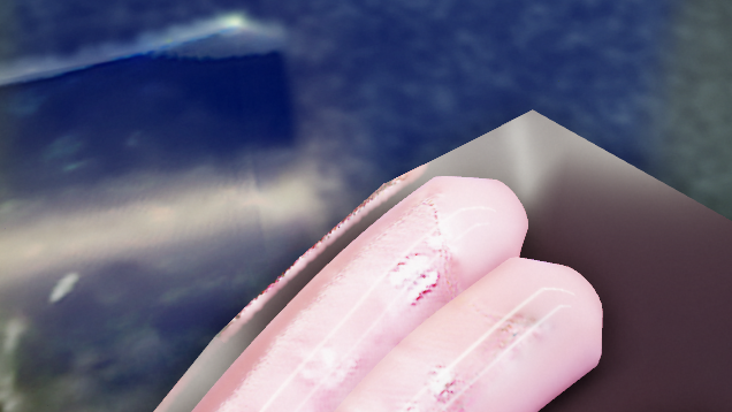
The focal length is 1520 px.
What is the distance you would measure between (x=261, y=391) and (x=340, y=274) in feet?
0.093

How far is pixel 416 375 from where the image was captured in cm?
27.6

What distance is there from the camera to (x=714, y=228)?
30.9cm

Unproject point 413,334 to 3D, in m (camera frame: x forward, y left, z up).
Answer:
(0.284, -0.009, -0.024)

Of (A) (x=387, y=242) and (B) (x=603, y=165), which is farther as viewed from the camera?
(B) (x=603, y=165)

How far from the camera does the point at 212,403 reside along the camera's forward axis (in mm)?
275

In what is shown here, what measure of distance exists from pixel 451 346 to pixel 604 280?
4.0 cm

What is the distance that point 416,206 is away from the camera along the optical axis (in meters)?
0.293

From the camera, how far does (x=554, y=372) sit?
11.22 inches

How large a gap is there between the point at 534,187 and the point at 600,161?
16 millimetres

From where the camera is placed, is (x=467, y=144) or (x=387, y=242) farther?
(x=467, y=144)

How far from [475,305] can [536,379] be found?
0.018 metres

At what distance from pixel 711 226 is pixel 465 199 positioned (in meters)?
0.054

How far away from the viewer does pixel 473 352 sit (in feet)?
0.915

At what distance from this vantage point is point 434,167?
1.014ft

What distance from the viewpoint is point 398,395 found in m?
0.274

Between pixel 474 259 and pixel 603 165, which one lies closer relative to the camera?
pixel 474 259

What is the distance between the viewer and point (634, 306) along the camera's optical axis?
0.986 feet

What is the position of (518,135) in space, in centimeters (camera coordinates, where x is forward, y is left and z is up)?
(31.2, -3.1, 1.5)

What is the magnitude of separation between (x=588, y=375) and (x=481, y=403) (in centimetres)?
2.9

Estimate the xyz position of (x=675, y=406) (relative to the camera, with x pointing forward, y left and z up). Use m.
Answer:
(0.294, -0.060, -0.039)
